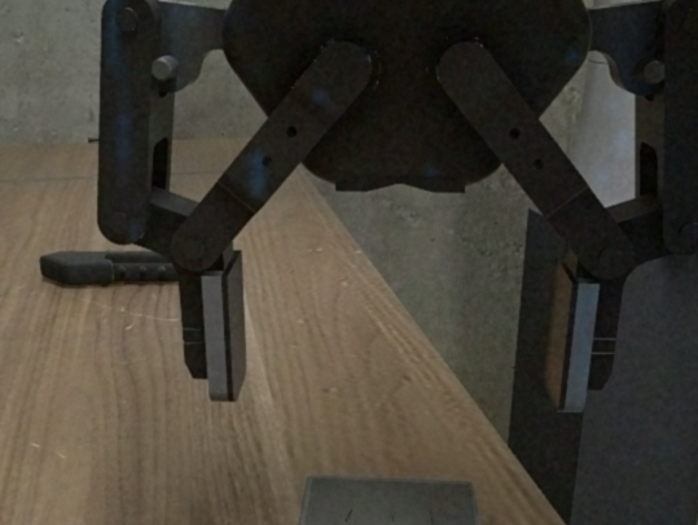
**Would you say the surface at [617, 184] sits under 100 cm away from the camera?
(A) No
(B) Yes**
(B)

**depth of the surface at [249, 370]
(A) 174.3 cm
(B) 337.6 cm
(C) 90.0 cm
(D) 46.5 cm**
(D)

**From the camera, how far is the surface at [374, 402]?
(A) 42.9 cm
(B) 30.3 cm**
(A)

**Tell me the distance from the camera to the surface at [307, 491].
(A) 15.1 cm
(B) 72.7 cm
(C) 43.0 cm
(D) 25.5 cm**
(D)

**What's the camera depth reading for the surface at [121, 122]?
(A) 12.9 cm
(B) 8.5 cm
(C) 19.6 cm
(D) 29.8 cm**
(C)

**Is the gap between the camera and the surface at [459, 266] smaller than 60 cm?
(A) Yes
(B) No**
(B)

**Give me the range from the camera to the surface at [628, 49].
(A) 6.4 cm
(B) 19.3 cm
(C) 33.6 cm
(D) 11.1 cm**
(B)

